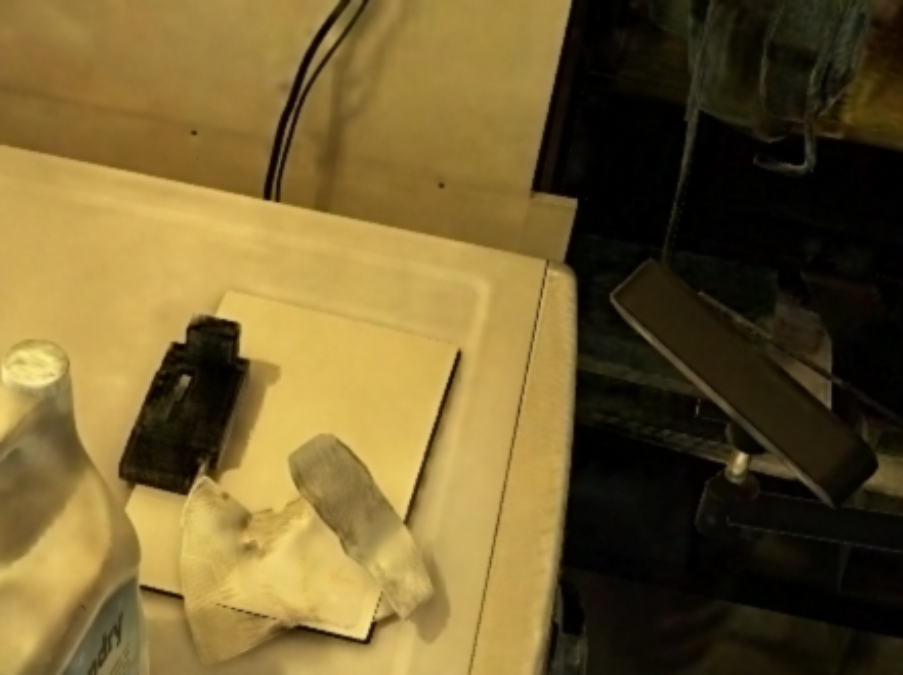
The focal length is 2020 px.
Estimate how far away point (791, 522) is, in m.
1.119
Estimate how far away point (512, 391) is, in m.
1.520
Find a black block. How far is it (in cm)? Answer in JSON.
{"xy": [181, 412], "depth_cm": 140.5}
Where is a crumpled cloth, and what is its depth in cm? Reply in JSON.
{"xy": [320, 532], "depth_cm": 137.6}
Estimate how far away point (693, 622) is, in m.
2.701
